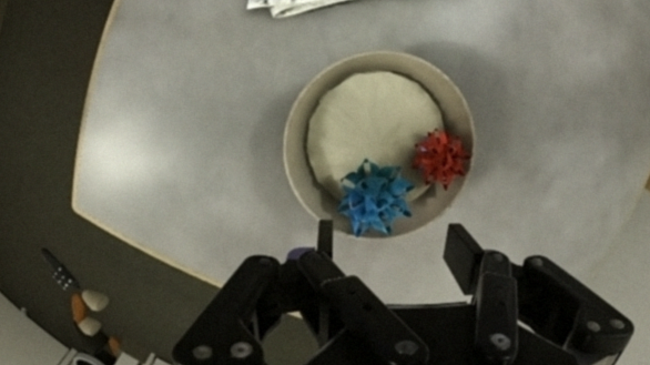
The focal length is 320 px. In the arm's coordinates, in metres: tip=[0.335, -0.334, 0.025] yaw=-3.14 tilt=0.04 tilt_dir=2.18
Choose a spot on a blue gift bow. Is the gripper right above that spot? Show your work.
Blue gift bow: at (372, 204)
Where the gripper would land: (373, 190)
Error right in the image ~ -0.001 m
Error up in the image ~ -0.010 m
Image right, in the arm's axes = (cos(yaw), sin(yaw)) = (cos(-3.14), sin(-3.14)) = (-1.000, -0.002)
Image up, in the arm's axes = (-sin(yaw), cos(yaw)) = (0.002, -1.000)
Move = error right * image right + error up * image up = -0.001 * (-1.000, -0.002) + (-0.010) * (0.002, -1.000) = (0.001, 0.010) m
Goal = tip + move = (0.335, -0.334) + (0.001, 0.010) = (0.336, -0.324) m
Distance to move = sqrt(0.001**2 + 0.010**2) = 0.010 m
Lined up (within 0.02 m)? 0.010 < 0.02, so yes
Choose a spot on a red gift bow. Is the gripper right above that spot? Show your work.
Red gift bow: at (444, 149)
Where the gripper would land: (373, 190)
Error right in the image ~ 0.055 m
Error up in the image ~ 0.031 m
Image right, in the arm's axes = (cos(yaw), sin(yaw)) = (cos(-3.14), sin(-3.14)) = (-1.000, -0.002)
Image up, in the arm's axes = (-sin(yaw), cos(yaw)) = (0.002, -1.000)
Move = error right * image right + error up * image up = 0.055 * (-1.000, -0.002) + 0.031 * (0.002, -1.000) = (-0.055, -0.031) m
Goal = tip + move = (0.335, -0.334) + (-0.055, -0.031) = (0.280, -0.365) m
Distance to move = sqrt((-0.055)**2 + (-0.031)**2) = 0.063 m
Lined up (within 0.02 m)? 0.063 >= 0.02, so no
